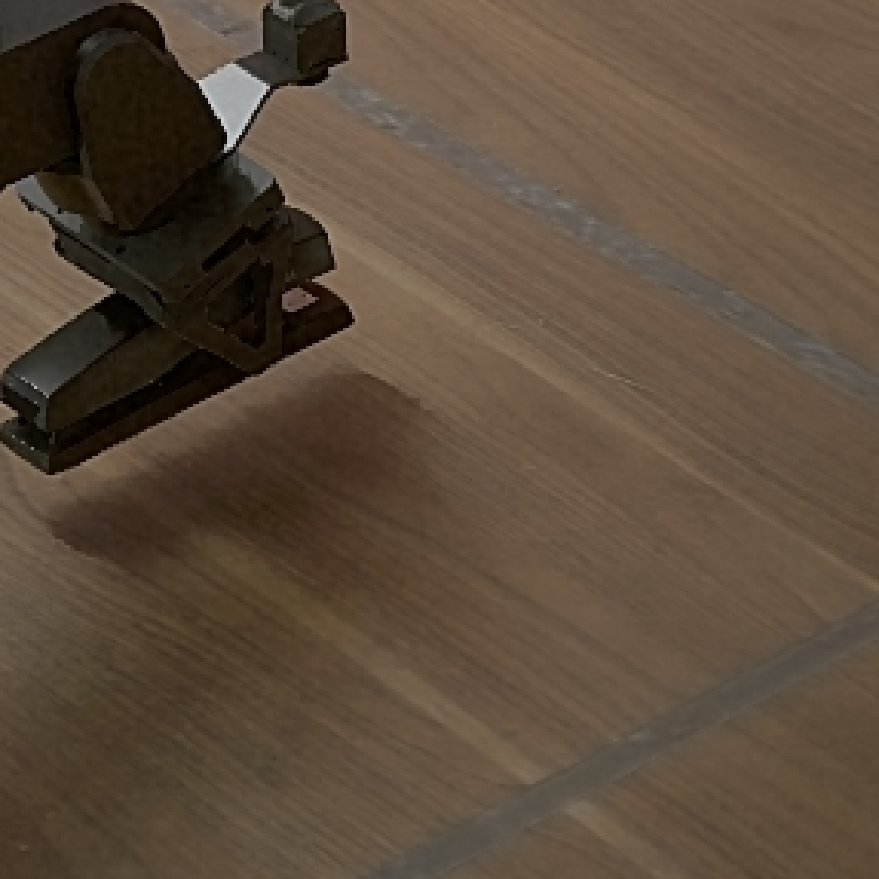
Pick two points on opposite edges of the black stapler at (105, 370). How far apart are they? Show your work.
Physical size: about 5.3 cm
Opposite edges: (77, 316), (139, 434)
Apparent size = sqrt((139 - 77)^2 + (434 - 316)^2) = 133 px
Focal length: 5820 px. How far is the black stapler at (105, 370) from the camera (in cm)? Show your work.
Depth = focal length * physical size / apparent size = 5820 * 5.3 / 133 = 231.9 cm
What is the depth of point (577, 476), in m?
2.314
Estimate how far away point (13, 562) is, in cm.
229.8
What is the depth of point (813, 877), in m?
2.078
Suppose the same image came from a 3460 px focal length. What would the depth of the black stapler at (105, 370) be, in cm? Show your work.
Depth = focal length * physical size / apparent size = 3460 * 5.3 / 133 = 137.9 cm
